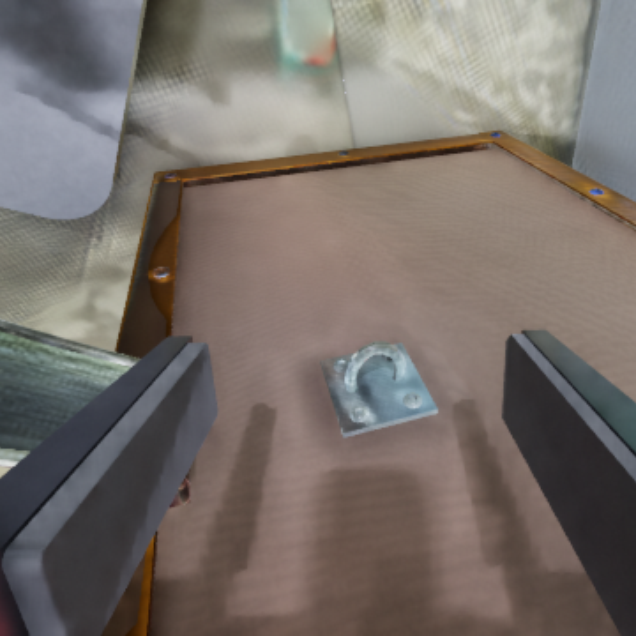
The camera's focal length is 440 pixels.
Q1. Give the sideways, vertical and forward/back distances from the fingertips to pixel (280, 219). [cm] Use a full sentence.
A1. Using the gripper's own axes, the move from the fingertips to pixel (280, 219) is 4.0 centimetres left, 0.4 centimetres up and 16.3 centimetres forward.

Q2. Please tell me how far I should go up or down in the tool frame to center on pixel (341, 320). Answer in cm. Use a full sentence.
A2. The TCP, moving up or down in the end effector's frame to center on pixel (341, 320), needs to go 2.1 centimetres down.

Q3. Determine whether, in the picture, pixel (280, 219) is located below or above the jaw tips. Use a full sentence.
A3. Pixel (280, 219) appears above the jaw tips in the picture.

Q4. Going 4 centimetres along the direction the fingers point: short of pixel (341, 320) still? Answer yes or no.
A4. Yes

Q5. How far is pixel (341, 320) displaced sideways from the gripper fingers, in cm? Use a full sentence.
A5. The lateral offset of pixel (341, 320) from the gripper fingertips is 0.6 centimetres left.

